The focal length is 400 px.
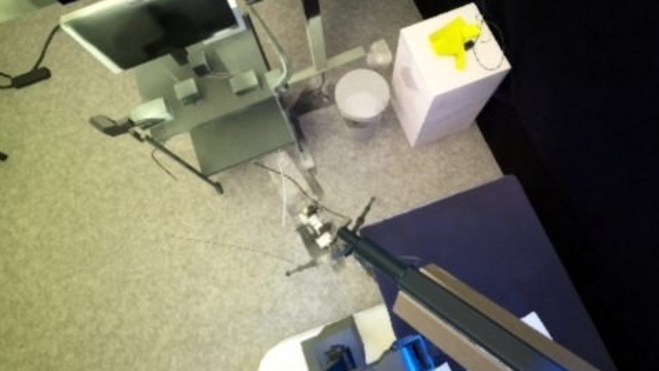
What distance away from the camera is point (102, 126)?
1419 millimetres

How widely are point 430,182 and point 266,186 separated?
0.962 meters

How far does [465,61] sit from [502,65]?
15.7 cm

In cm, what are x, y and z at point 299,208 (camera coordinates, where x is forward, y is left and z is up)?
(233.4, 17.2, -13.5)

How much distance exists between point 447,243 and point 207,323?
146.6 centimetres

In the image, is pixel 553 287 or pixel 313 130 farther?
pixel 313 130

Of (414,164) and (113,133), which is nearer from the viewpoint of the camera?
(113,133)

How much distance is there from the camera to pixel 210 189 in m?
2.398

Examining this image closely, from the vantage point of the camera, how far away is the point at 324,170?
237.9cm

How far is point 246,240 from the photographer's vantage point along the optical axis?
7.583 ft

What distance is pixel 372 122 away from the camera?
2077 mm

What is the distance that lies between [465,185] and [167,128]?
63.52 inches

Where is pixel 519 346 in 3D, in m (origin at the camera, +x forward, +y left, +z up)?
(0.672, -0.311, -0.264)

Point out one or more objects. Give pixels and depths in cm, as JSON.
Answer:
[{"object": "cart", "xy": [189, 90], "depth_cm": 155.1}, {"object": "pail", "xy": [353, 90], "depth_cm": 199.8}, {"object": "white cabinet", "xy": [432, 106], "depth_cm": 180.6}]

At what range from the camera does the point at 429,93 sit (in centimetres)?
172.9

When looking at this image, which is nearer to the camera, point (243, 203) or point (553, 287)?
point (553, 287)

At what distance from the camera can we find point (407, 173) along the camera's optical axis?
7.682ft

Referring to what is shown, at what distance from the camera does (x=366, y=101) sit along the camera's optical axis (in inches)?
77.94
